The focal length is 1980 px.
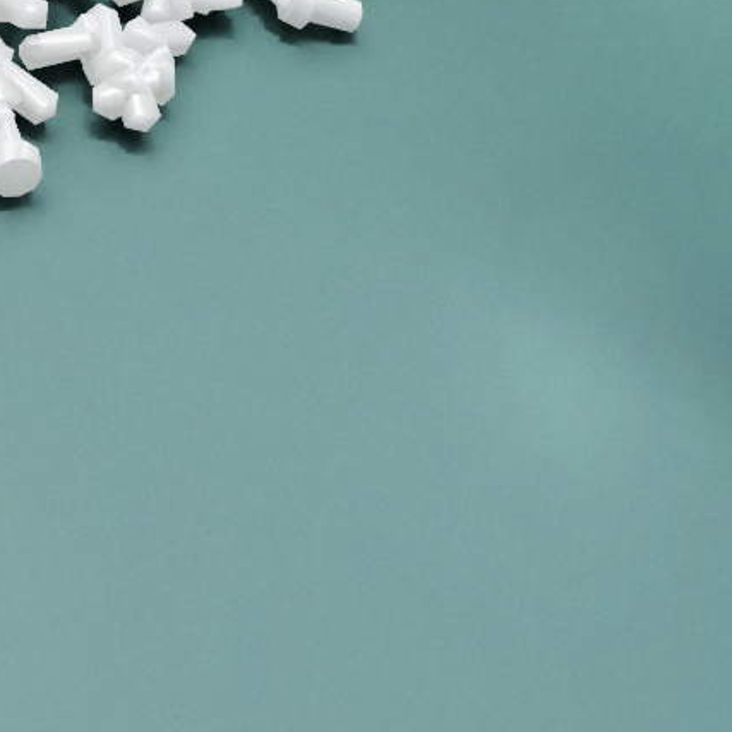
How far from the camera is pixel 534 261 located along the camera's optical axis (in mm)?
170

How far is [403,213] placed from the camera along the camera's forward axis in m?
0.169

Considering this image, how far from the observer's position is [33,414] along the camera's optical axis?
146 mm

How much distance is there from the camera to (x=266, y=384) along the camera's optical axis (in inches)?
6.06

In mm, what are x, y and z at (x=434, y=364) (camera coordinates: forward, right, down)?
(160, 6, 0)

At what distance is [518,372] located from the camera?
0.162 m

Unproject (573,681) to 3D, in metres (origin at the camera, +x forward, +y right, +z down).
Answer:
(0.147, 0.015, 0.023)

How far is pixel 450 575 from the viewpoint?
0.149 meters

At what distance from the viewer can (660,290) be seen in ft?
0.567

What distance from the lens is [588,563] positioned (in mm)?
154

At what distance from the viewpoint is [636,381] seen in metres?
0.166
